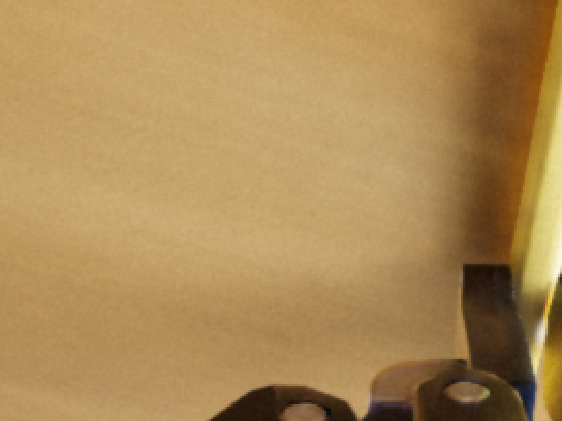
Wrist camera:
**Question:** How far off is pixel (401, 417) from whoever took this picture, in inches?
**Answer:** ~5.1in

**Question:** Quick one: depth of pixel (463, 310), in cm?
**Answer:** ~15.3cm

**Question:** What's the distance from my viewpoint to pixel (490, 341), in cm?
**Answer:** ~14.2cm

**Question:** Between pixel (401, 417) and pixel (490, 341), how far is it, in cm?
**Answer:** ~1.9cm

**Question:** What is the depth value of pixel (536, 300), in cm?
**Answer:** ~16.3cm

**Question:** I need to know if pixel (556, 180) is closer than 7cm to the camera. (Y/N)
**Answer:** N

